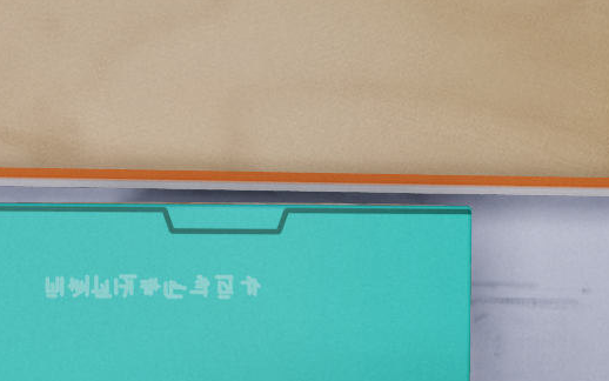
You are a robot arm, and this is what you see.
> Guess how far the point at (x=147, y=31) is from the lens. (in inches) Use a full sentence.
Looking through the camera, the point at (x=147, y=31) is about 8.5 in away.
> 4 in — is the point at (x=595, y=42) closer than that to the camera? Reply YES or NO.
NO
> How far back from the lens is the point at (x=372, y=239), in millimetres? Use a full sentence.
The range from the camera to the point at (x=372, y=239) is 122 mm.
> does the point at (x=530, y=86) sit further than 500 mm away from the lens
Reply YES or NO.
NO
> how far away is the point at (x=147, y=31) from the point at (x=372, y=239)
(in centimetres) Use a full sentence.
A string stretched from the point at (x=372, y=239) to the point at (x=147, y=31) would measure 11.4 cm.
